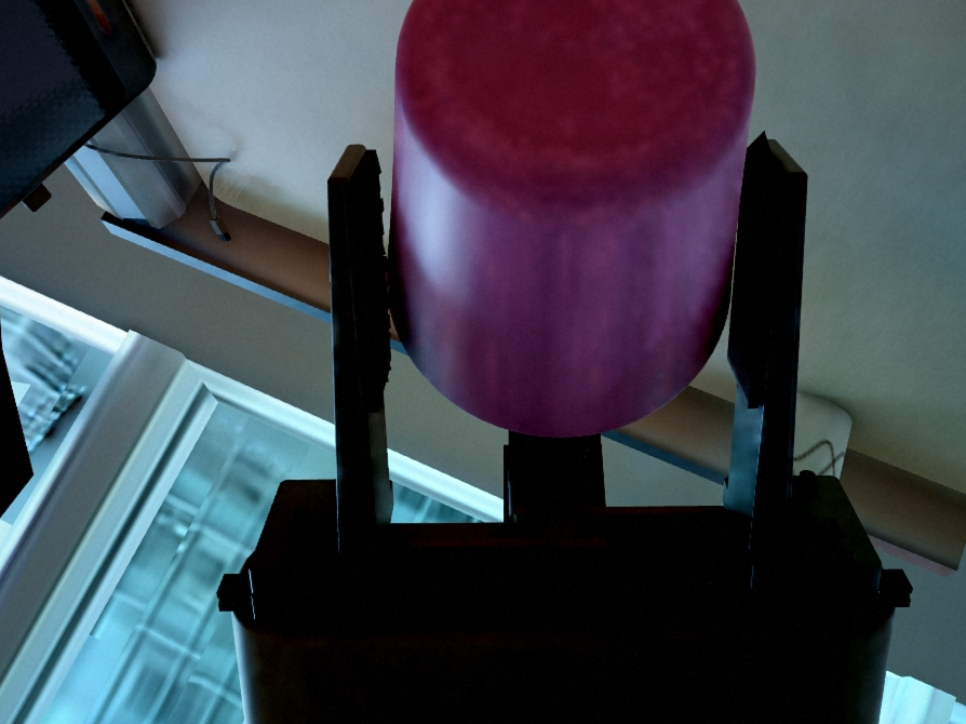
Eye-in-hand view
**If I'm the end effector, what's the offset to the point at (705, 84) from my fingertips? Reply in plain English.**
Move the gripper 2.6 centimetres to the right, 0.5 centimetres up and 7.9 centimetres forward.

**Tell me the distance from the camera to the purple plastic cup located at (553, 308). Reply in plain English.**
Maybe 17.9 centimetres.

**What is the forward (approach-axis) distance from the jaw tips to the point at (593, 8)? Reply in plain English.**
Approximately 8.9 centimetres.

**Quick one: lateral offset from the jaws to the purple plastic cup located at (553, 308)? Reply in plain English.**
Around 0.6 centimetres to the right.

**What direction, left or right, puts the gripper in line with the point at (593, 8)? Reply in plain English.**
Right!

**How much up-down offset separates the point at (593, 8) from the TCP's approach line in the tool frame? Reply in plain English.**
Just 1.4 centimetres up.

